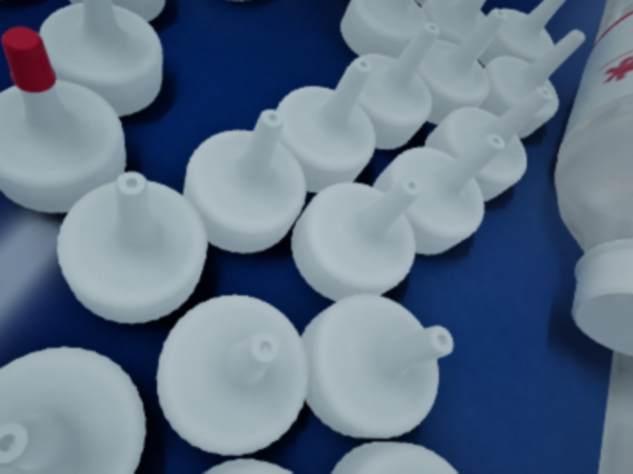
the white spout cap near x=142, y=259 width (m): 0.032
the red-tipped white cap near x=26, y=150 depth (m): 0.094
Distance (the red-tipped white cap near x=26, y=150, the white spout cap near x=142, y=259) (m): 0.038
